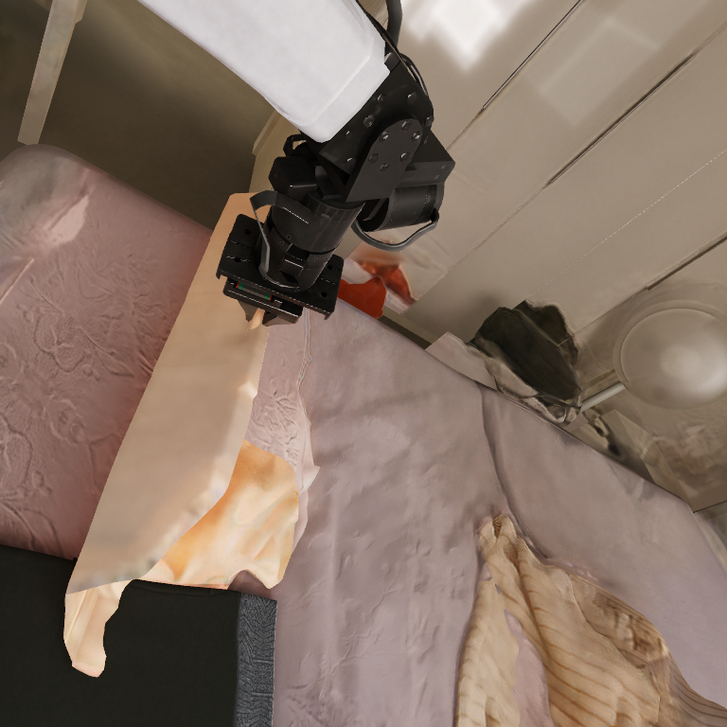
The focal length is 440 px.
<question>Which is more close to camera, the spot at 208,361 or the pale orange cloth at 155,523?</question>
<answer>the pale orange cloth at 155,523</answer>
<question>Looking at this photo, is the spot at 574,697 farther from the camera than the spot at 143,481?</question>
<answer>yes</answer>
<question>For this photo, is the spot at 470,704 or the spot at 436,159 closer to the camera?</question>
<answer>The nearer one is the spot at 436,159.</answer>
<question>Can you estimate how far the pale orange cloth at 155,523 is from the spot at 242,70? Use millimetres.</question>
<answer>Looks like 274 mm.</answer>
